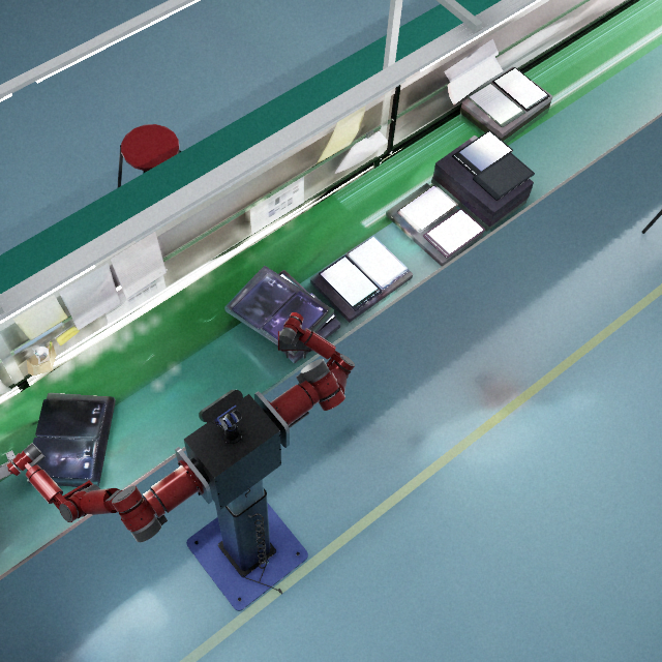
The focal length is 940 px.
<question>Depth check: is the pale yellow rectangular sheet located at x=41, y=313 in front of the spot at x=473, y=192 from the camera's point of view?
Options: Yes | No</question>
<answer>Yes</answer>
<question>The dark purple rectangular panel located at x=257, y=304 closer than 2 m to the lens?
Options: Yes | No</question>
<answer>No</answer>
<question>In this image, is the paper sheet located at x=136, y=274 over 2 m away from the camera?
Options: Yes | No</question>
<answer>Yes</answer>
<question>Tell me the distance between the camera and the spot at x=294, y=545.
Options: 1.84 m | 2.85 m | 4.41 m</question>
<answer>4.41 m</answer>
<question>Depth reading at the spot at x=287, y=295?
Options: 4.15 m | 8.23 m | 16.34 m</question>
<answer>4.15 m</answer>
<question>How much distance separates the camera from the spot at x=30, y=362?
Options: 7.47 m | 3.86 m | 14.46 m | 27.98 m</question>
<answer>3.86 m</answer>
